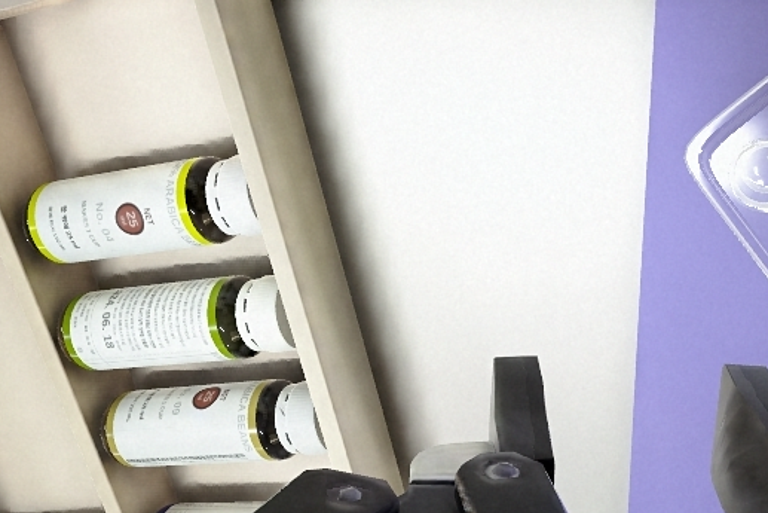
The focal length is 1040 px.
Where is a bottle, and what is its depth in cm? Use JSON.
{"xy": [168, 321], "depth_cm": 29.7}
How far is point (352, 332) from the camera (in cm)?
30.2
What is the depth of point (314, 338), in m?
0.282
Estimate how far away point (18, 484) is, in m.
0.382
